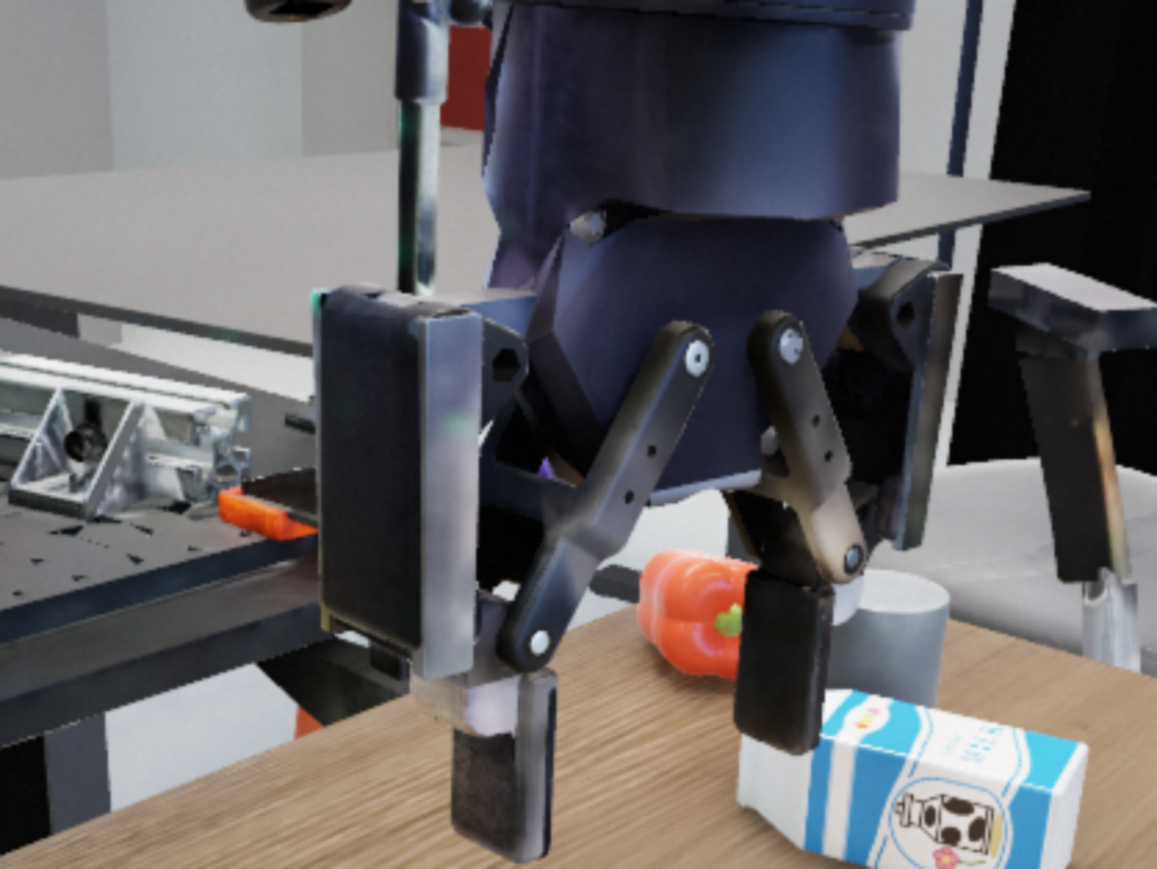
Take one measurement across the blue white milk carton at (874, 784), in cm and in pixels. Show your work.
True span ≈ 10.8 cm
Edges: (739, 753), (1073, 830)
Span in the image = √((1073 - 739)² + (830 - 753)²) = 343 px
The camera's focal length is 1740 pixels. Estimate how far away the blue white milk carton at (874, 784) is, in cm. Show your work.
Distance from the camera = focal length · true span / span in the image = 1740 · 10.8 / 343 = 54.8 cm
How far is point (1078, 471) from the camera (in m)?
1.115
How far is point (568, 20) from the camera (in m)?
0.277
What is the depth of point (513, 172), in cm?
29.1
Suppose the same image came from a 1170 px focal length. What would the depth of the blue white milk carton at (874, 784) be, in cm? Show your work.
Distance from the camera = focal length · true span / span in the image = 1170 · 10.8 / 343 = 36.8 cm
